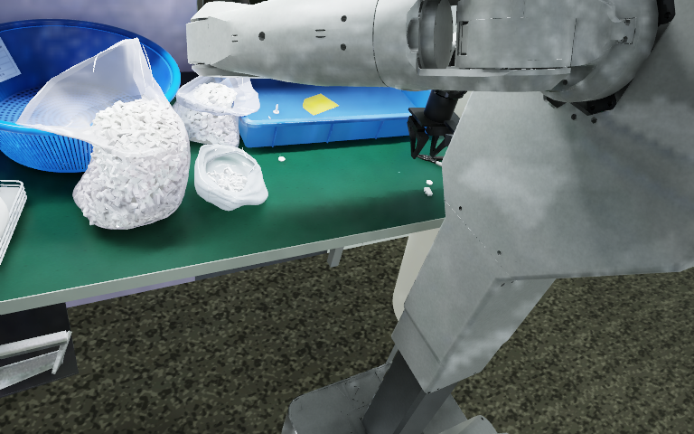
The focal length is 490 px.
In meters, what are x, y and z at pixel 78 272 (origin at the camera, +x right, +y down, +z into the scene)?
(-0.433, 0.090, 0.790)

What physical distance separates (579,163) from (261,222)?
578 millimetres

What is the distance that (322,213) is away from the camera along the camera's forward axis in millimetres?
1015

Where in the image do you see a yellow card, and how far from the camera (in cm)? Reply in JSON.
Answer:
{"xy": [323, 104], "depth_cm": 131.1}

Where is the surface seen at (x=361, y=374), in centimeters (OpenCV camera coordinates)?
(4.3, 48.7, 151.2)

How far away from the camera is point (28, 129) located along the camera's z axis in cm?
79.0

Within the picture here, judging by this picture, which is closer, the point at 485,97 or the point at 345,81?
the point at 345,81

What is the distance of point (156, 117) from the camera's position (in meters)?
0.81

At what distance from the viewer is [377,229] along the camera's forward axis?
3.336ft

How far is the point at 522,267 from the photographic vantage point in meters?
0.73

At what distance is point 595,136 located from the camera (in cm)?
59.3

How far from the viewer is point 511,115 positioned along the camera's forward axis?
701 millimetres

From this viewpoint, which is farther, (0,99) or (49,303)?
(0,99)

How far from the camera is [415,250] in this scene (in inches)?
68.94

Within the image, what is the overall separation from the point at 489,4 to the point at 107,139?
60.1cm

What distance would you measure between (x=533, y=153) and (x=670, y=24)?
219mm

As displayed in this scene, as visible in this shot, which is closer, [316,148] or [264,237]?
[264,237]

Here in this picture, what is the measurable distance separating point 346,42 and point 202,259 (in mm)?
486
